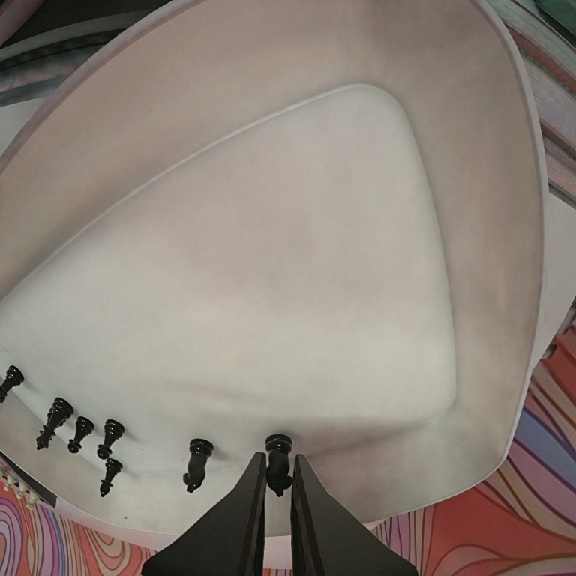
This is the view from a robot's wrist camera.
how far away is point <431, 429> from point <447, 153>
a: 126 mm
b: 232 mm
a
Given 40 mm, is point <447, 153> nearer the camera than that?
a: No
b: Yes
a
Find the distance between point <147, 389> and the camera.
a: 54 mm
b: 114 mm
b
